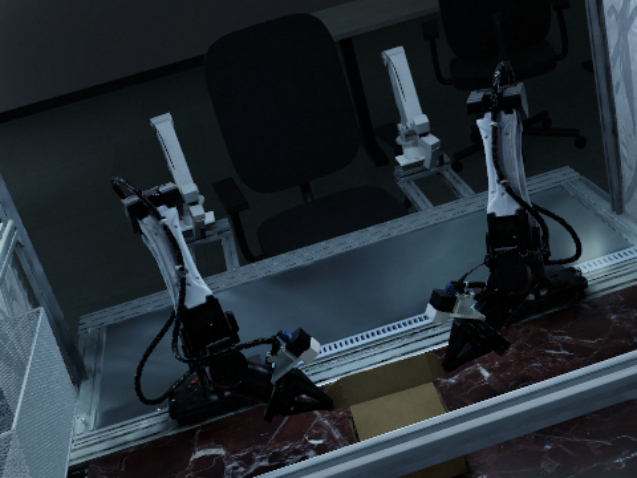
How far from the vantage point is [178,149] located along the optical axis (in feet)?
7.228

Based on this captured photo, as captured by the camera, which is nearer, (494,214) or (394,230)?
(494,214)

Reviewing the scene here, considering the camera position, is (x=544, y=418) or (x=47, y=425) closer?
(x=544, y=418)

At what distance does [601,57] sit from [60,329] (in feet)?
3.994

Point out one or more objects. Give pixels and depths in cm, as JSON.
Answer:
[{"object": "white wire basket", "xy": [44, 454], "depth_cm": 117.5}]

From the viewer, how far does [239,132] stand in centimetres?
305.4

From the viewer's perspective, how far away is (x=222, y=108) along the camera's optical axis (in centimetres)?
302.4

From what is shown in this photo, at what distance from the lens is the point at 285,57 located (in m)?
3.039

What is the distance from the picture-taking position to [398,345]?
1703 mm

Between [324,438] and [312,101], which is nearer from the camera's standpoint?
[324,438]

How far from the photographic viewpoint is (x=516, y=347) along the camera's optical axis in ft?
5.247

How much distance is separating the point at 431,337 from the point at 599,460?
1.519 ft

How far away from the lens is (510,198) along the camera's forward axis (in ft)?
4.812

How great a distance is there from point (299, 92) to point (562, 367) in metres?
1.779

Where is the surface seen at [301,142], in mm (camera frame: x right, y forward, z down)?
(-57, 3110, -331)

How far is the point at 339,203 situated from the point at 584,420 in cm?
181.6

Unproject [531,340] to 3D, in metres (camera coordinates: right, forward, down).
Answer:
(0.380, 1.606, 0.181)

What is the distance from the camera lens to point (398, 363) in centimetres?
146.4
